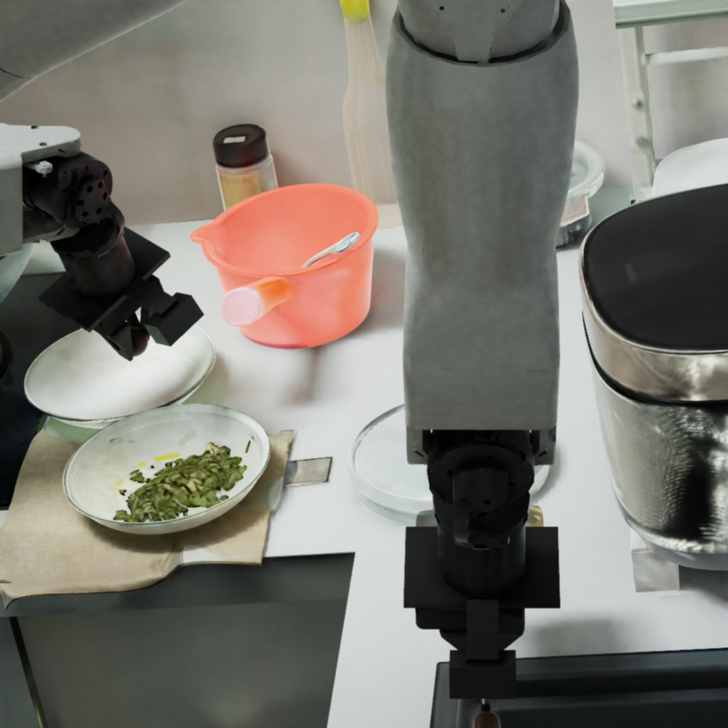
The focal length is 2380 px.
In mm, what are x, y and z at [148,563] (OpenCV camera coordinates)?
(-179, 165, 1971)

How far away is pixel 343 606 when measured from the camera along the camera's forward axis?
2025 mm

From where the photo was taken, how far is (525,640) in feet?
5.970

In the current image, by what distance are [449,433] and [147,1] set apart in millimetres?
361

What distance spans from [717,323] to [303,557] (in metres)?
0.438

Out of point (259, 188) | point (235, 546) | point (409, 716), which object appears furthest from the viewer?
point (259, 188)

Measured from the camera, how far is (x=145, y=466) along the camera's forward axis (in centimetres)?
208.9

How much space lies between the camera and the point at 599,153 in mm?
2341

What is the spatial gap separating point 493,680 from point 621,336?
1.074ft

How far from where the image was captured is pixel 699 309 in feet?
5.644

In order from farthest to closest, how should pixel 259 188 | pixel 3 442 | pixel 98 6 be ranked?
pixel 259 188 > pixel 3 442 > pixel 98 6

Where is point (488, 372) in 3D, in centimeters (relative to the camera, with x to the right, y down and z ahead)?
(7.3, 0.5, 138.6)

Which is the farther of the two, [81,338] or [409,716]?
[81,338]

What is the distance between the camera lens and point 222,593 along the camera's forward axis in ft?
6.519

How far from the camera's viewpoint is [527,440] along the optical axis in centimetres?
147.1

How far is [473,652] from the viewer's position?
1.502m

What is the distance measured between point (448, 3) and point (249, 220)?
3.615 feet

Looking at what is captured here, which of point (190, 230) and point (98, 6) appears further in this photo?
point (190, 230)

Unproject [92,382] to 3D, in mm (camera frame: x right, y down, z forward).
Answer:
(-254, 17, 2225)

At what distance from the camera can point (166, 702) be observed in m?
2.101

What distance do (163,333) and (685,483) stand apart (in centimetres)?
50.0

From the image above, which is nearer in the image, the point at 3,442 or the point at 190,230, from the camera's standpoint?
the point at 3,442

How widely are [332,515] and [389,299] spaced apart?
0.351m
